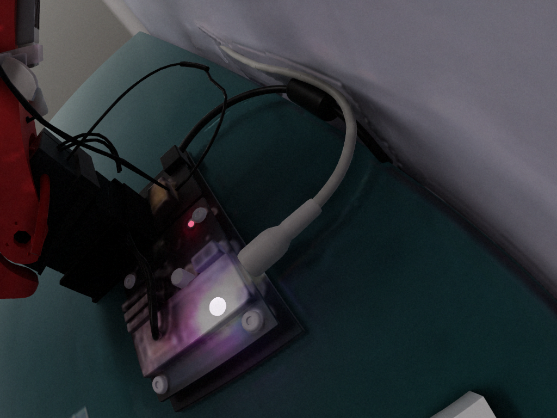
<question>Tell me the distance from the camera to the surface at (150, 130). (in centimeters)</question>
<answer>Roughly 19.8 centimeters.</answer>
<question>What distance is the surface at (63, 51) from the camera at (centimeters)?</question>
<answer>Roughly 116.0 centimeters.</answer>
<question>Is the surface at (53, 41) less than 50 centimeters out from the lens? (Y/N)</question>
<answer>N.</answer>
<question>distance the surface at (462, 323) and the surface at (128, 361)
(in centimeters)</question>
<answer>Roughly 12.9 centimeters.</answer>
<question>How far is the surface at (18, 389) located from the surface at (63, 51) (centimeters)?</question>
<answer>Roughly 180.3 centimeters.</answer>
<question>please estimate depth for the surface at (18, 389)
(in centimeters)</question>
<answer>Roughly 12.8 centimeters.</answer>
